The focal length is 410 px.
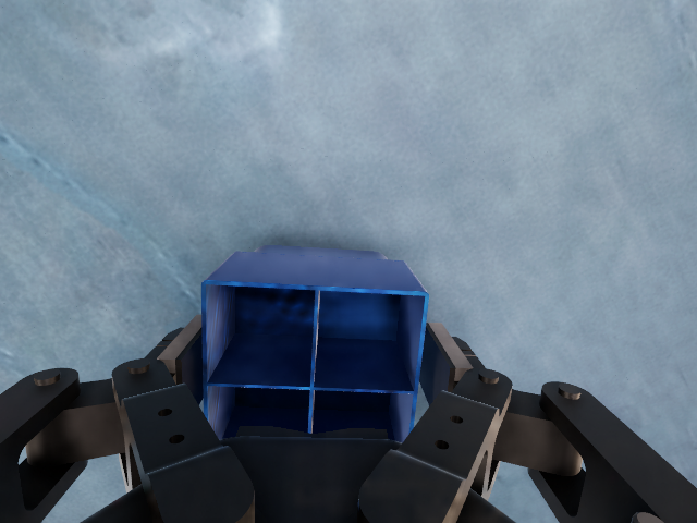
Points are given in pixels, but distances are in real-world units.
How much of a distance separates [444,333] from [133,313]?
0.130m

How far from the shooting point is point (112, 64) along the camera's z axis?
0.501ft

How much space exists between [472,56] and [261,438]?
5.92 inches

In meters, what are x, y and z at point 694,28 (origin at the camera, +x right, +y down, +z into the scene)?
(0.132, -0.089, 0.158)

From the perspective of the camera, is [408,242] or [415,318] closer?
[415,318]

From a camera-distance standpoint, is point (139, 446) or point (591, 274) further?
point (591, 274)

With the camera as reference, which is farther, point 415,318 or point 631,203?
point 631,203

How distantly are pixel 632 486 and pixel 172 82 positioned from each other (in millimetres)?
178

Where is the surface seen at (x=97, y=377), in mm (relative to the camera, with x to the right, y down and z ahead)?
(-111, 51, 183)

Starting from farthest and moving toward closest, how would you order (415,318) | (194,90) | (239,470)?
1. (194,90)
2. (415,318)
3. (239,470)

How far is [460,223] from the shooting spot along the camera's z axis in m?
0.172

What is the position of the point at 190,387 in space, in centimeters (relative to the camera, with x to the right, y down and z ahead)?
(-4.6, 3.6, 11.9)

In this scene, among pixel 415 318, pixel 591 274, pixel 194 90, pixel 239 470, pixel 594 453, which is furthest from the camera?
pixel 591 274

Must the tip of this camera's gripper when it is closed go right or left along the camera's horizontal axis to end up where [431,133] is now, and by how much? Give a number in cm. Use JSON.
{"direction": "right", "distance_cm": 4.3}

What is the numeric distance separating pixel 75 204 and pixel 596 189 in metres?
0.212

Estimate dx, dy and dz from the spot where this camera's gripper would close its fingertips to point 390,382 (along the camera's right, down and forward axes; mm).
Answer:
(23, 8, -25)

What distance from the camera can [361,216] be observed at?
0.558 feet

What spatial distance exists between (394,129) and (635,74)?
0.096m

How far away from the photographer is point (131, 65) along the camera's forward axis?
153 millimetres

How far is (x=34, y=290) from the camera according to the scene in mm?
172

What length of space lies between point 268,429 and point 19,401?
53 millimetres

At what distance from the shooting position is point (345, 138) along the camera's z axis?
16.2 centimetres

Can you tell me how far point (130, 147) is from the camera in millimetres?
160

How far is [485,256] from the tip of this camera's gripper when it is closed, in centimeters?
7.9

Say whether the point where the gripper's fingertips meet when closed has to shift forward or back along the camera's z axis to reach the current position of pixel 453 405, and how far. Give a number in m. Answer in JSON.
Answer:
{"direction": "back", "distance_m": 0.067}

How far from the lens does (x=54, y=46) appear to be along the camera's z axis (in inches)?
5.93

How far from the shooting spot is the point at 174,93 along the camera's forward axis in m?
0.156
